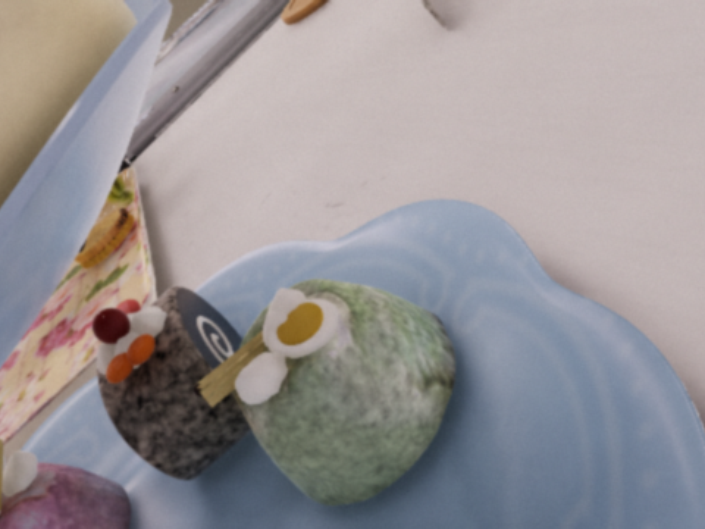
> Checking: how far is the green cake seen at (388, 375) from my camera right now (cm)?
15.7 centimetres
> Checking: how far is pixel (570, 379) from my camera right now (cm)?
13.7 centimetres
> Checking: how far is pixel (281, 365) from my camera right now (cm)?
15.5 centimetres
> Checking: how far is pixel (146, 249) from my camera right now (cm)?
37.1 centimetres
> Checking: how far is pixel (231, 216) from my camera right now (cm)?
37.6 centimetres
> Checking: how far is pixel (0, 485) from my camera right now (cm)?
19.9 centimetres
